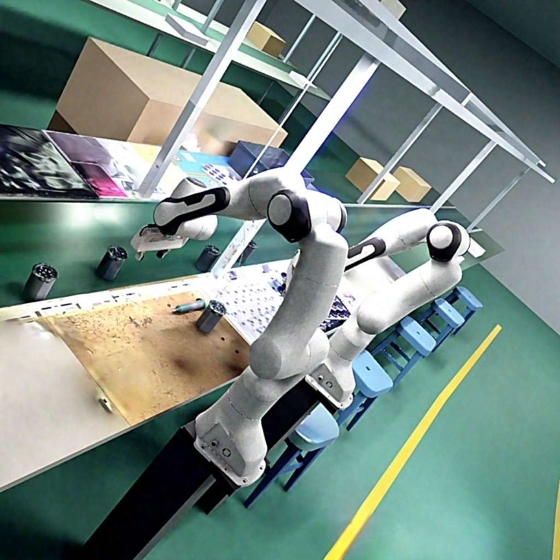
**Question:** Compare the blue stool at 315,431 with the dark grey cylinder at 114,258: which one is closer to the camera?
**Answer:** The nearer one is the dark grey cylinder.

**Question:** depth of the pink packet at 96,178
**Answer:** Its depth is about 2.08 metres.

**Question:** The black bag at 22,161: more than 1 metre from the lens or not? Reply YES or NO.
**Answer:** YES.

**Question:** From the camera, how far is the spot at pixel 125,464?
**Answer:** The spot at pixel 125,464 sits about 2.16 metres away.

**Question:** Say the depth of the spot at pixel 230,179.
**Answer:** It's about 2.95 metres away.

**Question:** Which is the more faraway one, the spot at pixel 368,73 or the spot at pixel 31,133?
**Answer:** The spot at pixel 31,133.

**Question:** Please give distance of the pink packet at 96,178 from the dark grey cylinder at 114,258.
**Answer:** I get 0.57 metres.

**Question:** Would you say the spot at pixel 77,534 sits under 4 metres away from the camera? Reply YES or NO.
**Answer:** YES.

